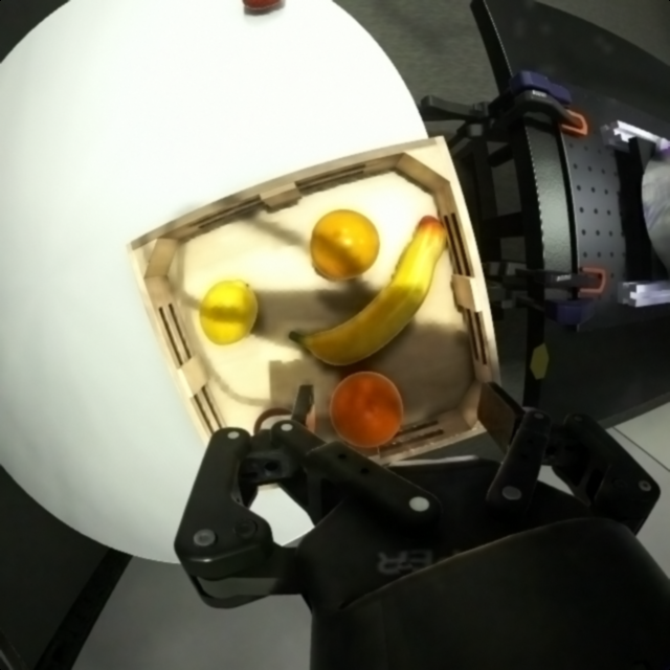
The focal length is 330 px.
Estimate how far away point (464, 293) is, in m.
0.285
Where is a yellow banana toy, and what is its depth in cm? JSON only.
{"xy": [404, 296], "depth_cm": 27.9}
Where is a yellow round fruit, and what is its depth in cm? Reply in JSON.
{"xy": [354, 240], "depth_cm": 24.6}
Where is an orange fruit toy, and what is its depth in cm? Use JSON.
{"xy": [353, 415], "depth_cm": 27.4}
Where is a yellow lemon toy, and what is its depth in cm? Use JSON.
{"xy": [224, 321], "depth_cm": 26.7}
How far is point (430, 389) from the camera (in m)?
0.336
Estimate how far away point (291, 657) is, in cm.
54.5
